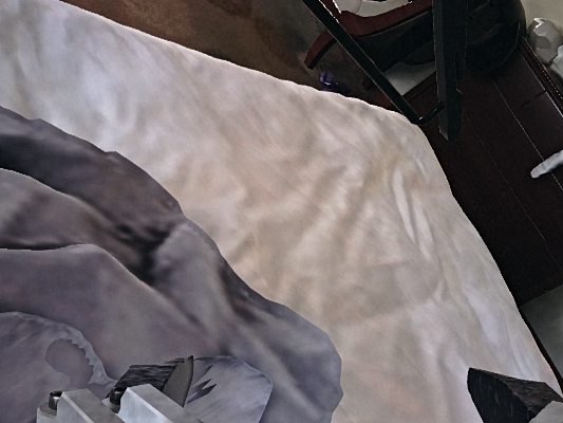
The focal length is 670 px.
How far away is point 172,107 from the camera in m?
0.885

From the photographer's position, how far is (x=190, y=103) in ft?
3.033

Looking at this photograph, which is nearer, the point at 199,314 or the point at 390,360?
the point at 199,314

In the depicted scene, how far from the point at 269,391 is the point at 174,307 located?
0.372 feet

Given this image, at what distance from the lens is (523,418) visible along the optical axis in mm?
166

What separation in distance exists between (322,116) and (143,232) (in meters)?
0.758

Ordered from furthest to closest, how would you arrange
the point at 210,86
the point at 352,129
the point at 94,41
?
the point at 352,129 → the point at 210,86 → the point at 94,41

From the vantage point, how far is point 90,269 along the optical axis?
1.563ft

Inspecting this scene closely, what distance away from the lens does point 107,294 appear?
0.474 metres

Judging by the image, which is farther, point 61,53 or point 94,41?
point 94,41

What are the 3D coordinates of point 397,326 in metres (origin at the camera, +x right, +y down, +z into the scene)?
(0.187, 0.184, 1.070)

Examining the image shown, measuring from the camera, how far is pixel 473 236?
1659 millimetres

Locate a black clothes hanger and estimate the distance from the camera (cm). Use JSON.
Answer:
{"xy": [454, 20], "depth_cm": 45.9}

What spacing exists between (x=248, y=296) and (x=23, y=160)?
27.6cm

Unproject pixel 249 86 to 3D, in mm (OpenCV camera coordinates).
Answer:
(-53, -209, 1113)

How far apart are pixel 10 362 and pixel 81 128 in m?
0.406

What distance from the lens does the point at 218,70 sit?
1.063 m

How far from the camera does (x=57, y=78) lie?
29.87 inches
